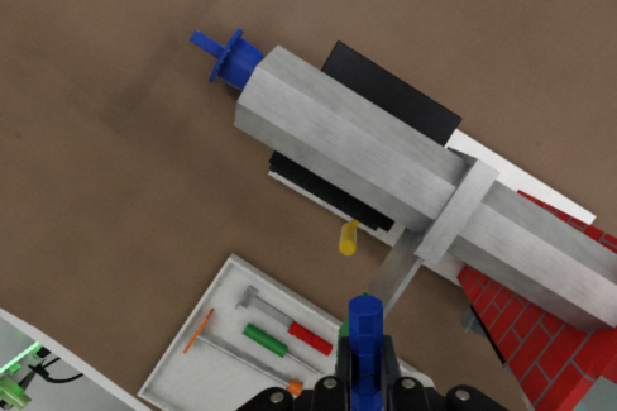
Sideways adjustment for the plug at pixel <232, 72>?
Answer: Laterally, the plug at pixel <232, 72> lies away from the gripper tips by 0.130 metres to the left.
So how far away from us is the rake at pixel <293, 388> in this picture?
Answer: Looking through the camera, the rake at pixel <293, 388> is about 0.414 metres away.
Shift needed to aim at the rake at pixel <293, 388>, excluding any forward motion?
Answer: To center the rake at pixel <293, 388> on the tool axis, the gripper moves 0.083 metres to the left and 0.184 metres down.
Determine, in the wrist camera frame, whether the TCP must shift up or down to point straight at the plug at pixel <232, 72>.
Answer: From the wrist cam's viewpoint, getting the tool on the plug at pixel <232, 72> means going up.
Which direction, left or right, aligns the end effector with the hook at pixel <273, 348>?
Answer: With the gripper as reference, the hook at pixel <273, 348> sits to the left.
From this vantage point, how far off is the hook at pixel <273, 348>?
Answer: In this image, the depth of the hook at pixel <273, 348> is roughly 0.408 metres.
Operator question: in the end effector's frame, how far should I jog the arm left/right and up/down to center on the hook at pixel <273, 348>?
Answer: The in-plane displacement from the gripper axis to the hook at pixel <273, 348> amounts to 0.107 metres to the left and 0.129 metres down.
